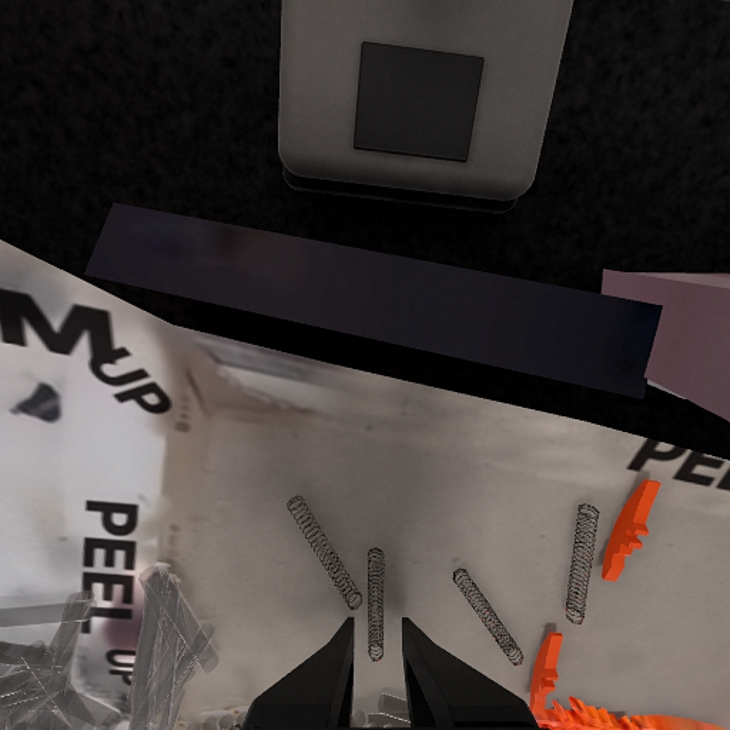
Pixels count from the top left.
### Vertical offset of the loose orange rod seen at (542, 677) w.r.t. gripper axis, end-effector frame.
down 2.9 cm

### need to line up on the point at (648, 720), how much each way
right 14.1 cm, down 6.5 cm

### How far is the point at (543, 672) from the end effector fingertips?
8.2 cm

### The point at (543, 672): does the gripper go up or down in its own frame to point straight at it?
down

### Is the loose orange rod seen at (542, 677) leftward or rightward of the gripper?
right

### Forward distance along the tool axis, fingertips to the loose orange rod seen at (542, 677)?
1.2 cm

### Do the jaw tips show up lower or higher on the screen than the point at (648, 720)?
higher

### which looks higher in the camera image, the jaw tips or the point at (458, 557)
the point at (458, 557)

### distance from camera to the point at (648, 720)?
16.5 cm

